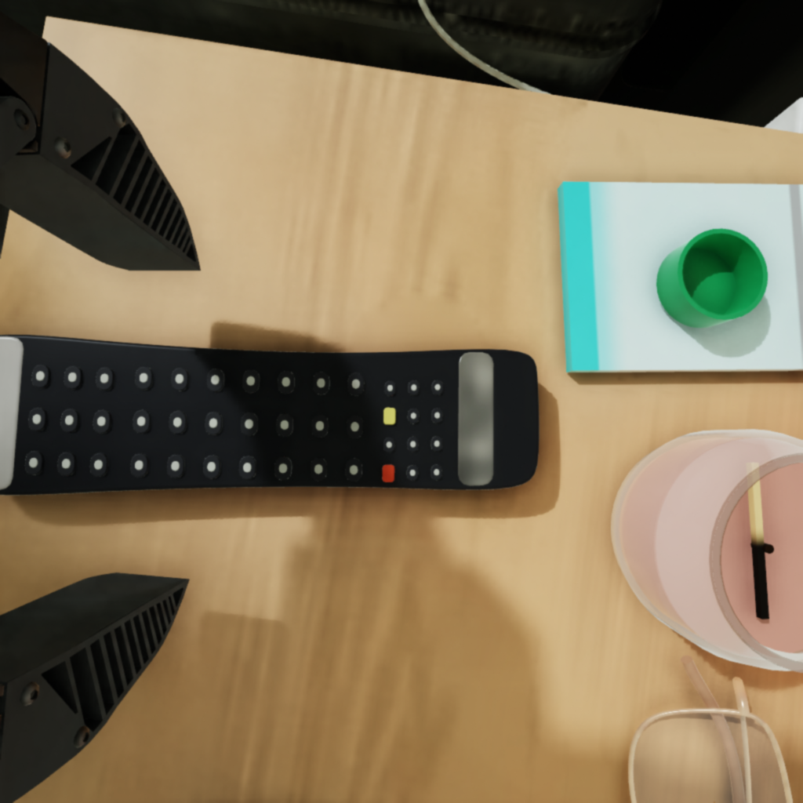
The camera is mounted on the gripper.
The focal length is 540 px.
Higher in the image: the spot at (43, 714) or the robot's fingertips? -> The robot's fingertips
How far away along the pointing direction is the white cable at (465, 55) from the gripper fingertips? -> About 14.2cm
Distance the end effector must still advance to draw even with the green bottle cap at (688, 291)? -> About 2.9cm
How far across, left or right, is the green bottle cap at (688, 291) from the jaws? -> 16.9cm right
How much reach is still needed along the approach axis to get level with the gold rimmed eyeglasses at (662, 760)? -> About 3.1cm
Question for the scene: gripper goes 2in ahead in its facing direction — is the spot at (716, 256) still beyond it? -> No
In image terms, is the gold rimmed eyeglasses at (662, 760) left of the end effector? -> No
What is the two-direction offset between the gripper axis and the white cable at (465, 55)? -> 9.1cm right, then 22.5cm up
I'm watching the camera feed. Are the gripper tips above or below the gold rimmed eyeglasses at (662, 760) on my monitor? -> Above
